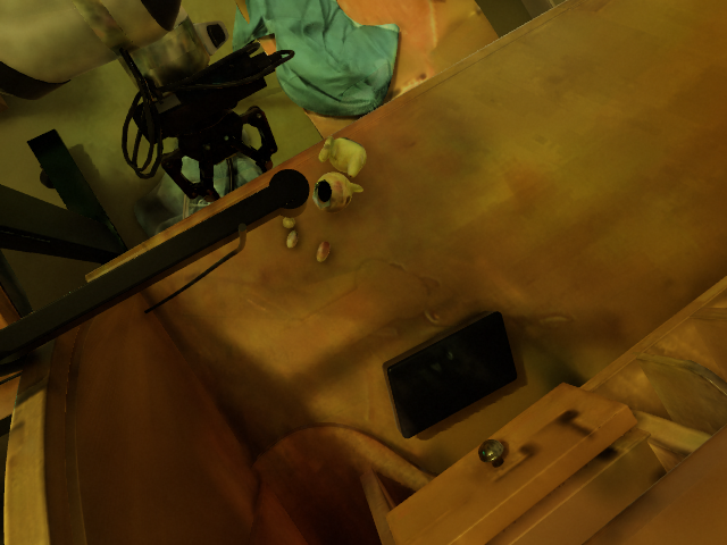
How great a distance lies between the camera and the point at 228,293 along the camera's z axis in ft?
1.69

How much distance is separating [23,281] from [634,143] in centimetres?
142.7

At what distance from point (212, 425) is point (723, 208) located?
2.409ft

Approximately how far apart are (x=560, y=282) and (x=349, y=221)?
29.1 centimetres

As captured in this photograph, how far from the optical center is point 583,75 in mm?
599

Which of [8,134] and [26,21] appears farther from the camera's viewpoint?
[8,134]

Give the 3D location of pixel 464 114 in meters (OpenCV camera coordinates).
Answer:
(0.131, -0.206, 0.570)

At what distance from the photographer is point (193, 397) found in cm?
45.7

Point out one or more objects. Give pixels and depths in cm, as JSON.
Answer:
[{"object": "rounded toy", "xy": [335, 150], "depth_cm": 47.5}]

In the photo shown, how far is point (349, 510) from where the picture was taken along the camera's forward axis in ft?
1.66

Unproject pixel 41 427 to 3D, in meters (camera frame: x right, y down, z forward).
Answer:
(-0.172, 0.083, 0.234)

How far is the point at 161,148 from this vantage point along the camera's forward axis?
0.42 metres

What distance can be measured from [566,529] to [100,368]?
1.151 ft

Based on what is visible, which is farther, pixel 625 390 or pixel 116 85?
pixel 116 85

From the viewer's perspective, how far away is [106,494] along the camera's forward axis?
24.8 cm

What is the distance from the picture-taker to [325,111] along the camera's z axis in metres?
0.88

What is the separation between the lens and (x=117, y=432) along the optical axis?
0.965 feet

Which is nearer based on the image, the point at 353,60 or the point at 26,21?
the point at 26,21
